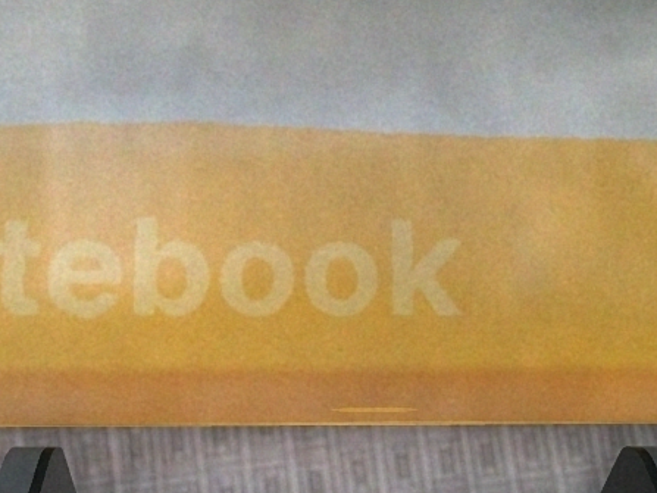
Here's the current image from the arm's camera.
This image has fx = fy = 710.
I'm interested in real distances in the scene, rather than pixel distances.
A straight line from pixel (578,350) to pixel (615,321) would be 0.8 centimeters long.
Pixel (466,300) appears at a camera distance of 12.8 centimeters.
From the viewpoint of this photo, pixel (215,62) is 12.8 centimeters away.
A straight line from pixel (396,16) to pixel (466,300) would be 5.3 centimeters long.
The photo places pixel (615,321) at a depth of 12.9 centimeters.
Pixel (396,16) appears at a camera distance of 13.1 centimeters.
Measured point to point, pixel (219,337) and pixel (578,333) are 6.2 centimeters apart.
